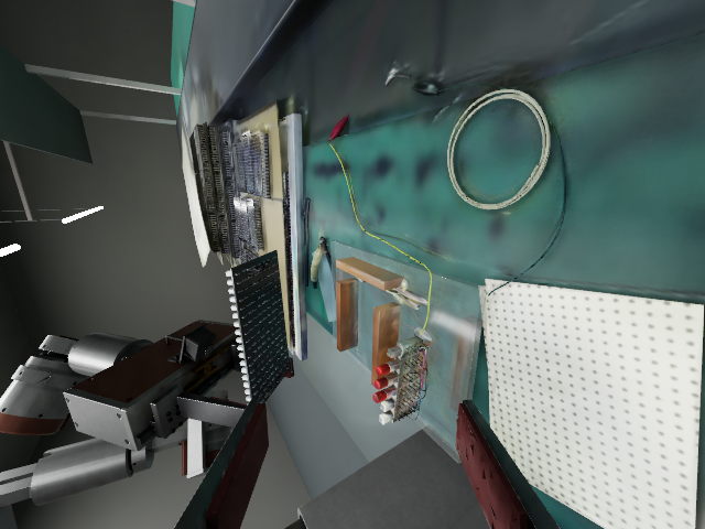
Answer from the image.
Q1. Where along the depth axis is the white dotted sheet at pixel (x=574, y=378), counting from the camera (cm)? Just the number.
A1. 19.9

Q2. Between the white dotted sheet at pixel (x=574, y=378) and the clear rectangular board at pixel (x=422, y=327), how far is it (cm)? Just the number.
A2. 12.8

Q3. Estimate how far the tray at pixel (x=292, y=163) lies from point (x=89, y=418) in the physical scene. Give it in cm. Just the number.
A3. 45.4

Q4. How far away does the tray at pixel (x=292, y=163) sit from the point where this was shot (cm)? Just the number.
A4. 53.5

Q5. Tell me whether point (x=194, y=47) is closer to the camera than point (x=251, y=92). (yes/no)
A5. No

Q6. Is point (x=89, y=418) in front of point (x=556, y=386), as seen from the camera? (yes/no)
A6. No

